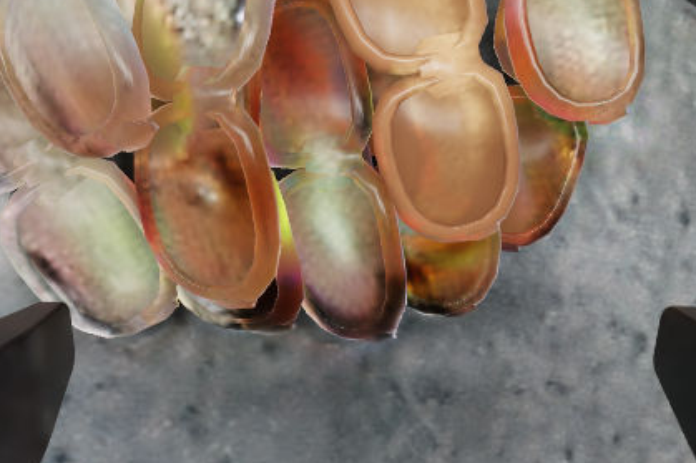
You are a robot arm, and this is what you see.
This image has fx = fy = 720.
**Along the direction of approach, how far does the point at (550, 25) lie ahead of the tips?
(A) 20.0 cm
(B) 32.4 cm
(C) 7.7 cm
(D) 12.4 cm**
D

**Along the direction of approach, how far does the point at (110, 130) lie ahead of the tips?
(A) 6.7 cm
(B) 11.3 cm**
A

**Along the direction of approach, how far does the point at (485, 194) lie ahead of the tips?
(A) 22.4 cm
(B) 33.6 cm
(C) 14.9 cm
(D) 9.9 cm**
D

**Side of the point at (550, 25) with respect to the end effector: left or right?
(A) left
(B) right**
B

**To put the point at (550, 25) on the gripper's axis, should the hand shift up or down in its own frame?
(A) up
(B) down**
A

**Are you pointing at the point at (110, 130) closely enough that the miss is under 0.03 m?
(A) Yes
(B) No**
B

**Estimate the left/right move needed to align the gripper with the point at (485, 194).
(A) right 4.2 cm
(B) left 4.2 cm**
A

